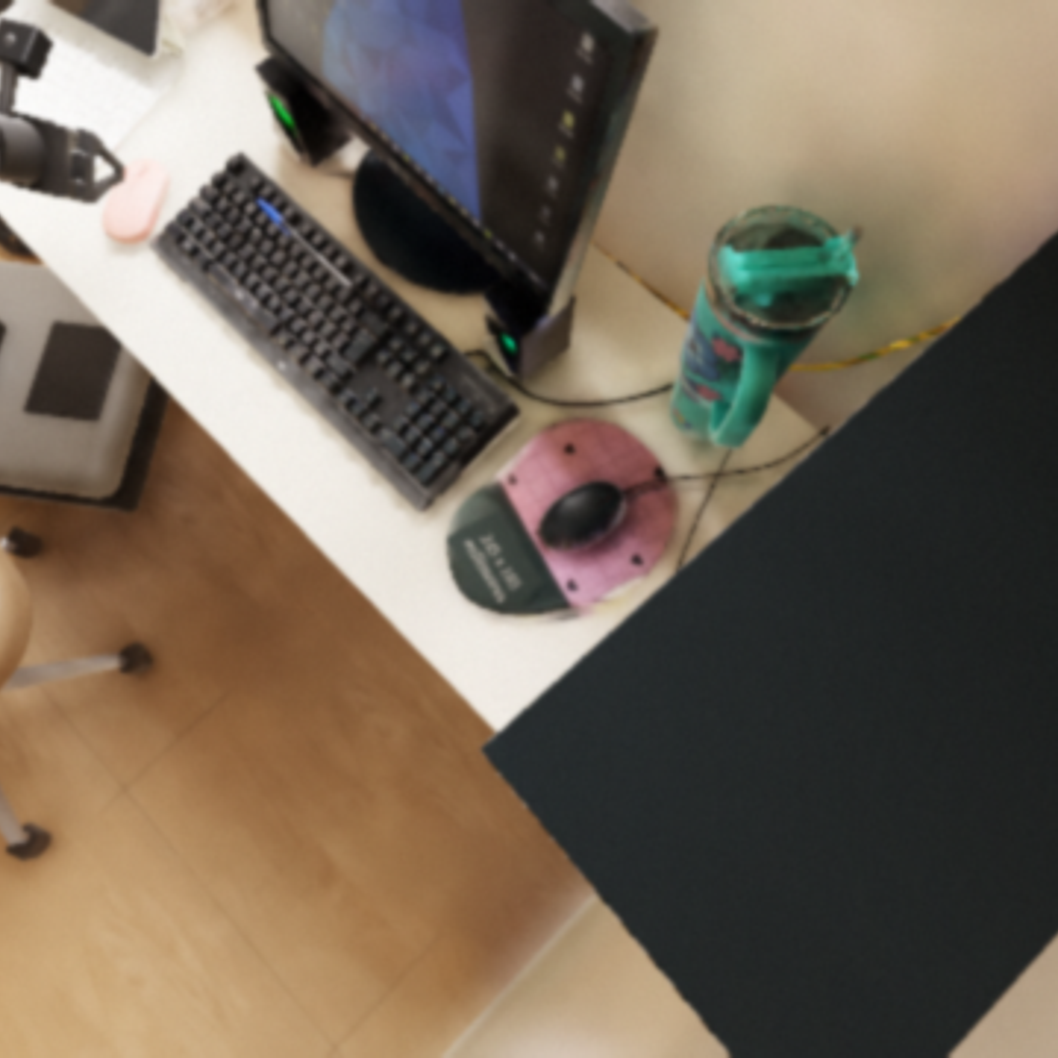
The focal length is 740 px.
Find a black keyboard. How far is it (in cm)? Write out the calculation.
Position in the image: (409, 415)
Endpoints: (285, 378), (381, 280)
Span in pixels = sqrt((381 - 285)^2 + (378 - 280)^2) = 137 px
Physical span: about 14.7 cm
Depth = focal length * physical span / span in pixels = 740 * 14.7 / 137 = 79.4 cm
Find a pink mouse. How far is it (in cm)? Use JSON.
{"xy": [133, 221], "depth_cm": 83.4}
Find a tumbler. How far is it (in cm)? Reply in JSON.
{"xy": [797, 289], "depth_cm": 54.2}
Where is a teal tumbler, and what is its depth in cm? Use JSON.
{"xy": [730, 383], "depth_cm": 61.8}
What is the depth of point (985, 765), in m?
0.292
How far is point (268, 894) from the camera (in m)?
1.389
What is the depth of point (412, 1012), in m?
1.335
